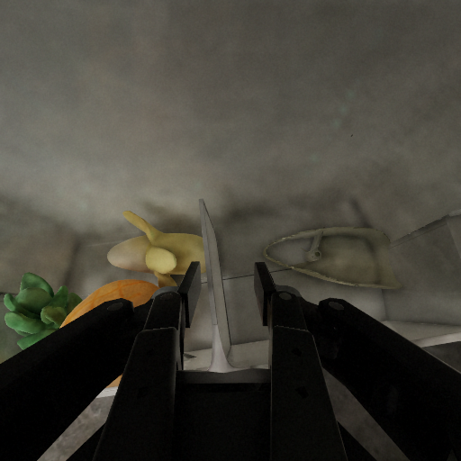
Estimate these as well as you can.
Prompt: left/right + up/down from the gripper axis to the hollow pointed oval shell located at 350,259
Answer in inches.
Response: You'd move 6.1 in to the right and 1.1 in down.

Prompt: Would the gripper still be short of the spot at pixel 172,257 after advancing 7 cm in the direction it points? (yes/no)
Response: No

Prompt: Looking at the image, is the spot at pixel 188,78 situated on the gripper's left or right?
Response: I'm going with left.

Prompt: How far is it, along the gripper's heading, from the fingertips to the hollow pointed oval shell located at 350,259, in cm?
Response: Approximately 9.0 cm.

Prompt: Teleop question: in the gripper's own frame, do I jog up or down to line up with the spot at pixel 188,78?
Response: In the gripper's own frame, pointing straight at the spot at pixel 188,78 requires the gripper to move up.

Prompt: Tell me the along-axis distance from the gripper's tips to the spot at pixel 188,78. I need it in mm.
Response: Around 15 mm forward.

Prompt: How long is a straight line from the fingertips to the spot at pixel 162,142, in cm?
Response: Looks like 12.0 cm.

